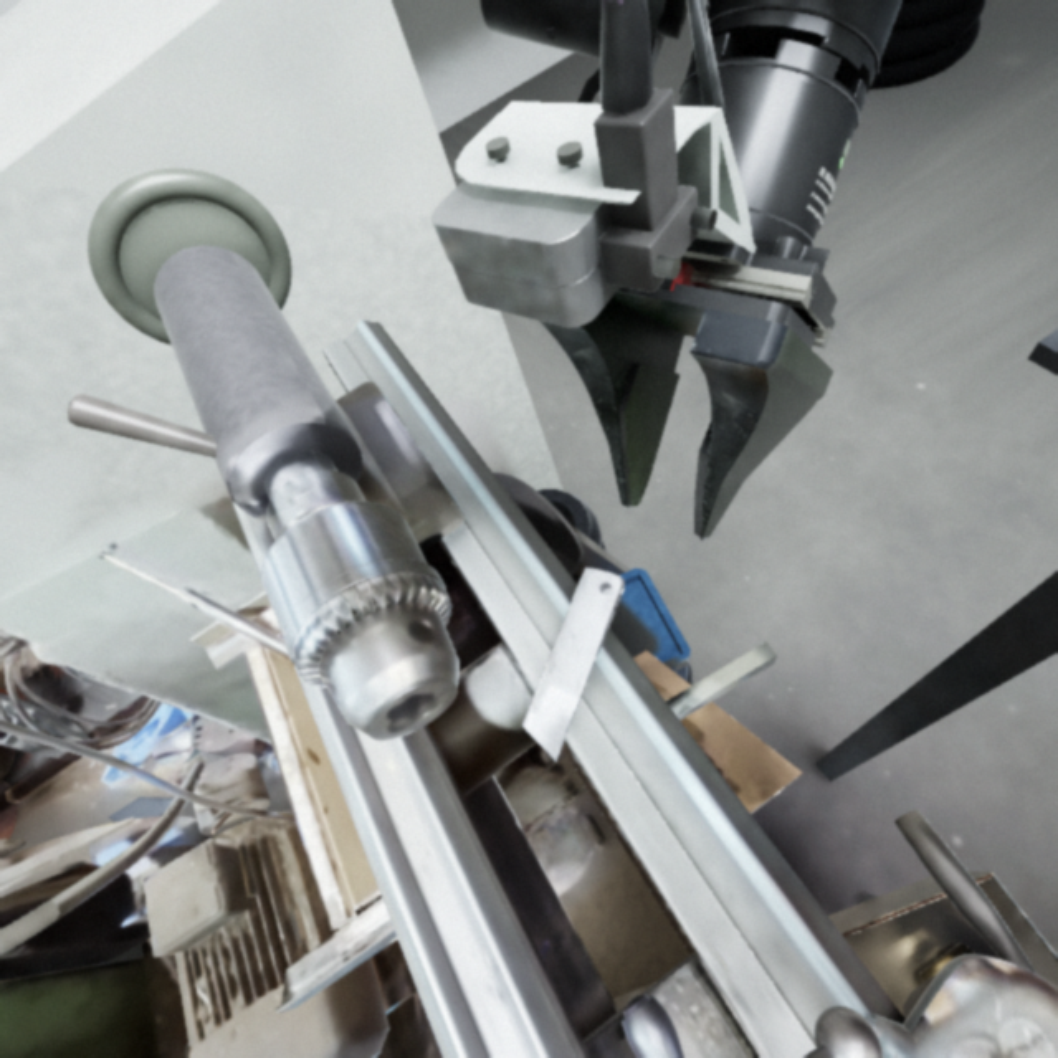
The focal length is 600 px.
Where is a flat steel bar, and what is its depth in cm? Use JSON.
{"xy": [586, 629], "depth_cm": 28.9}
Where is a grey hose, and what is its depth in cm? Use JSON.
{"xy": [47, 913], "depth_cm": 50.0}
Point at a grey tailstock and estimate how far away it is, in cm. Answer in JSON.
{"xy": [253, 369], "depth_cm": 23.0}
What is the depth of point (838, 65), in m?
0.174
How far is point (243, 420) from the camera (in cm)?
21.5
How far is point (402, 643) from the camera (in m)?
0.168
